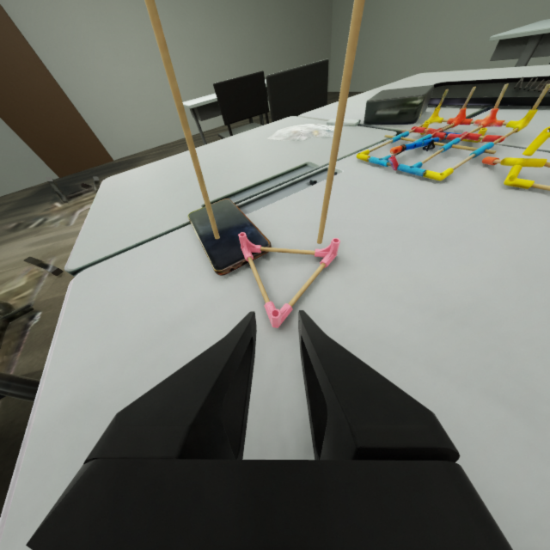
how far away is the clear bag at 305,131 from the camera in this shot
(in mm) 519mm
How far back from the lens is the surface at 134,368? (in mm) 168mm
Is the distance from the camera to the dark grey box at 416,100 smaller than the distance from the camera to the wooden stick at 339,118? no
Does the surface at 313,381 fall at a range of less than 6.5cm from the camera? no
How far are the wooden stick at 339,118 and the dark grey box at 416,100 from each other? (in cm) 51.2cm
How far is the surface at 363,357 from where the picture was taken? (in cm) 14.4cm
